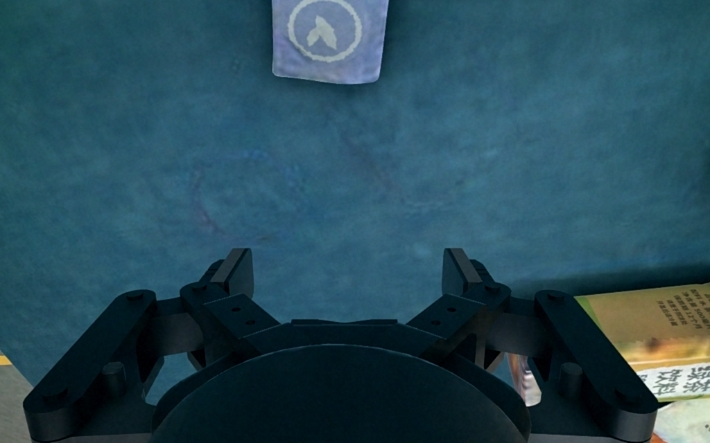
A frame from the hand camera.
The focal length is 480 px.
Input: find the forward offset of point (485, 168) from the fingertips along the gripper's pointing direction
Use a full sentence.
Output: The forward distance from the fingertips along the gripper's axis to point (485, 168) is 9.2 cm.
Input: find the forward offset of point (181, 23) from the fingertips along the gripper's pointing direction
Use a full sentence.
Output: The forward distance from the fingertips along the gripper's axis to point (181, 23) is 7.2 cm.
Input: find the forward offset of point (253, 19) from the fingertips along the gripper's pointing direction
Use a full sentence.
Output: The forward distance from the fingertips along the gripper's axis to point (253, 19) is 7.0 cm.
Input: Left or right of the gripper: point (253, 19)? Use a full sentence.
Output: Aligning the TCP with point (253, 19) requires a shift to the left.
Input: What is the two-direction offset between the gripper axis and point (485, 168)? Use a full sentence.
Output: It's 8.1 cm to the right and 2.5 cm up in the gripper's frame.
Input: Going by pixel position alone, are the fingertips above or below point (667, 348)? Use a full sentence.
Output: The fingertips appear above point (667, 348) in the picture.
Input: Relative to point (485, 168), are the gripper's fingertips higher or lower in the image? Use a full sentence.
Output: In the image, the gripper's fingertips appear lower than point (485, 168).
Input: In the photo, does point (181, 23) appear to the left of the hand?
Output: Yes
